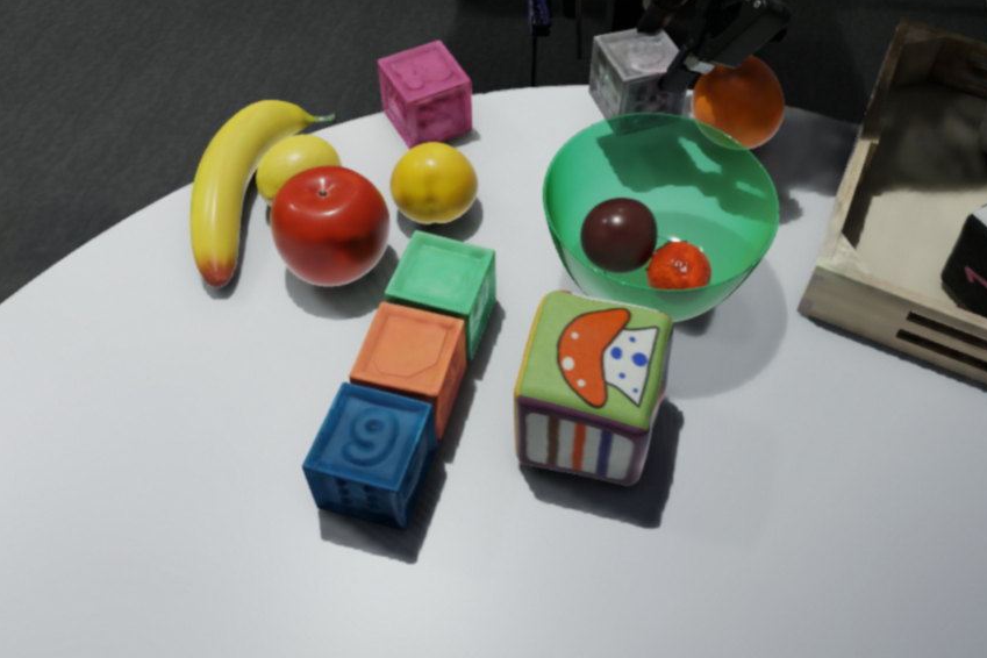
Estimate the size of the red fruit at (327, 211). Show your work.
Physical span: about 7.9 cm
Edge pixels: (316, 166), (345, 283)
Span in pixels = sqrt((345 - 316)^2 + (283 - 166)^2) = 121 px
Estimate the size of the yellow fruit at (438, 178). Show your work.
Physical span: about 5.9 cm
Edge pixels: (403, 214), (463, 154)
Span in pixels = sqrt((463 - 403)^2 + (214 - 154)^2) = 85 px
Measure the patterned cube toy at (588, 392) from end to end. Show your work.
Physical span: about 10.3 cm
Edge pixels: (572, 472), (608, 300)
Span in pixels = sqrt((608 - 572)^2 + (472 - 300)^2) = 176 px
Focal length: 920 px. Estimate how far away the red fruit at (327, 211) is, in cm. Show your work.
Distance from the camera = focal length * physical span / span in pixels = 920 * 7.9 / 121 = 60.1 cm
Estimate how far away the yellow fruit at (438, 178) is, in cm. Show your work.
Distance from the camera = focal length * physical span / span in pixels = 920 * 5.9 / 85 = 63.9 cm
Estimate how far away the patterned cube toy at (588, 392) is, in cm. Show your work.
Distance from the camera = focal length * physical span / span in pixels = 920 * 10.3 / 176 = 53.8 cm
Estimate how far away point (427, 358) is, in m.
0.535
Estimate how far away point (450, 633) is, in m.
0.486
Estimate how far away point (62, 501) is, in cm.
51.5
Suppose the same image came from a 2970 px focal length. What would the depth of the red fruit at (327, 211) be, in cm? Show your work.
Distance from the camera = focal length * physical span / span in pixels = 2970 * 7.9 / 121 = 193.9 cm
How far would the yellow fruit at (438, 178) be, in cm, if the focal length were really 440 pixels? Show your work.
Distance from the camera = focal length * physical span / span in pixels = 440 * 5.9 / 85 = 30.5 cm
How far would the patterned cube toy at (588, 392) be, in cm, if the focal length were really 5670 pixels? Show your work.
Distance from the camera = focal length * physical span / span in pixels = 5670 * 10.3 / 176 = 331.8 cm
